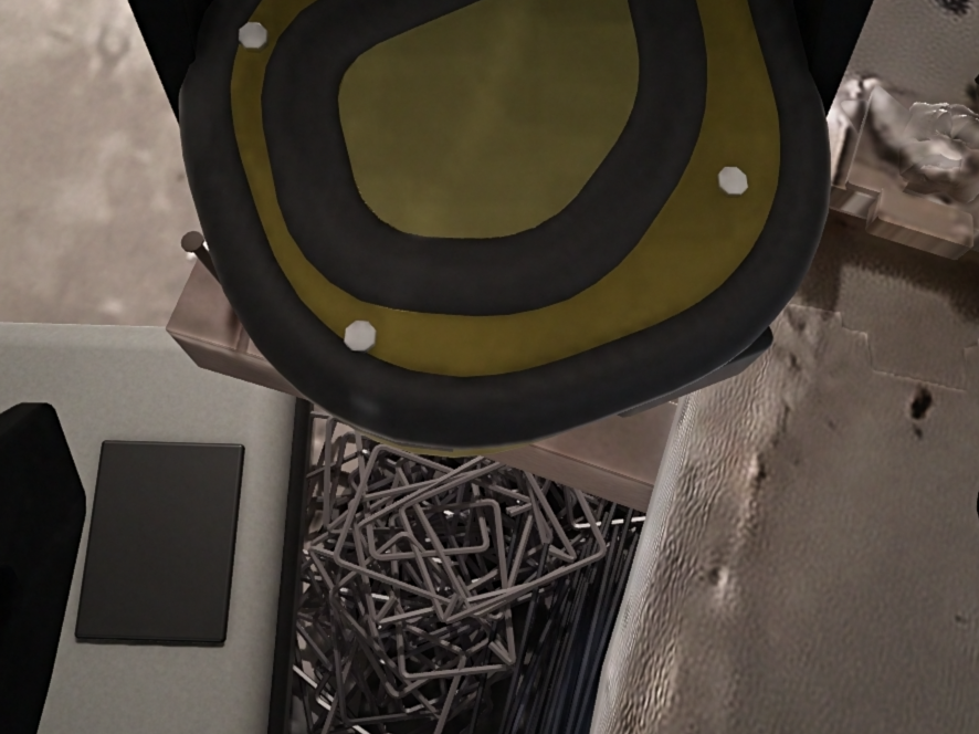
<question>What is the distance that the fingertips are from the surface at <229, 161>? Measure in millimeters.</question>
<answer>About 46mm</answer>
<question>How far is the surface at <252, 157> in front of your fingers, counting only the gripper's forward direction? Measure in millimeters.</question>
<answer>About 30mm</answer>
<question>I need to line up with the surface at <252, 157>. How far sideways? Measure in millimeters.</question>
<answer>Left: 30mm</answer>
